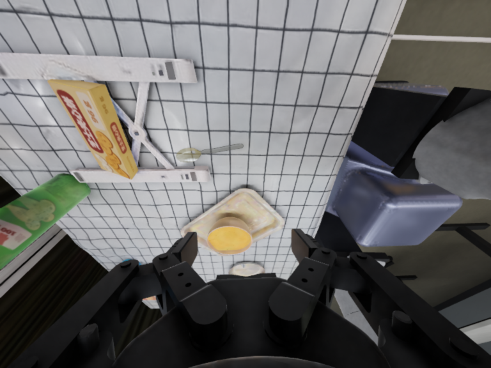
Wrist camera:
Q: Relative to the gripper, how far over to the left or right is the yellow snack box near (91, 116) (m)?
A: About 0.228 metres left.
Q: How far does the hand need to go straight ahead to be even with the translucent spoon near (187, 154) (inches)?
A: Close to 7.1 inches.
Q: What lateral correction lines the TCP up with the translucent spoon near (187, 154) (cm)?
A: My estimate is 11.1 centimetres left.
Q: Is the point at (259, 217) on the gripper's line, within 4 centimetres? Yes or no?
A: No.
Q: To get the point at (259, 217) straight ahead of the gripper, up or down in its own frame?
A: In the tool frame, pointing straight at the point at (259, 217) requires the gripper to move down.
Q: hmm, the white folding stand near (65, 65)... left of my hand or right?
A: Going by the photo, left.
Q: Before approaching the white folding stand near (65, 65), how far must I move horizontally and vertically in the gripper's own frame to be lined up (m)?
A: It's 0.247 metres left and 0.206 metres up in the gripper's frame.
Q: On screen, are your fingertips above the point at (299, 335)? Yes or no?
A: Yes.
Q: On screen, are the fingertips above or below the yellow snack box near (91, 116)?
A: In the picture, the fingertips are below the yellow snack box near (91, 116).
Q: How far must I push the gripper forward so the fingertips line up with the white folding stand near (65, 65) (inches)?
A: 3.9 inches.
